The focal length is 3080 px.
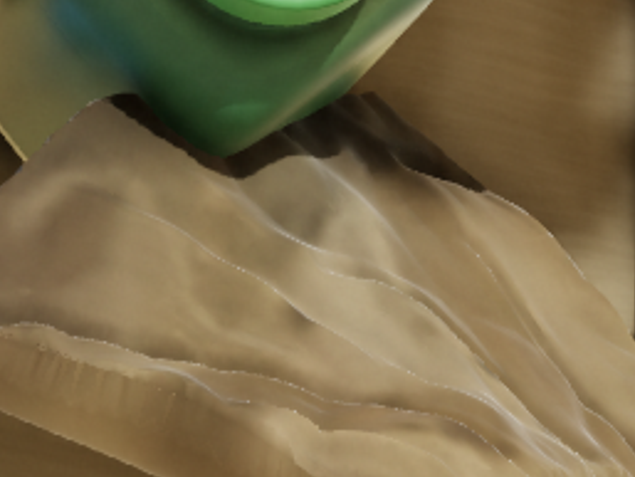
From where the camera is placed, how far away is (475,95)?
91.9 cm

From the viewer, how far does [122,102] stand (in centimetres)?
74.5

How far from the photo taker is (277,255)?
29.13 inches

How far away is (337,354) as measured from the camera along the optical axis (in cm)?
72.0

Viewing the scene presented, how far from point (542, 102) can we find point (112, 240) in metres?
0.241

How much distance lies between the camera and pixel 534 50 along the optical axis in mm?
926

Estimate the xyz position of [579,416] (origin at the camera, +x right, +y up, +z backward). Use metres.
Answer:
(0.068, -0.046, -0.805)

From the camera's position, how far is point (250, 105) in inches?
28.95

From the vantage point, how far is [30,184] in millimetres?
721

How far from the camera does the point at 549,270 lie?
2.831 feet

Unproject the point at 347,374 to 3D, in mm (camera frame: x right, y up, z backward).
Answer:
(7, -32, -717)
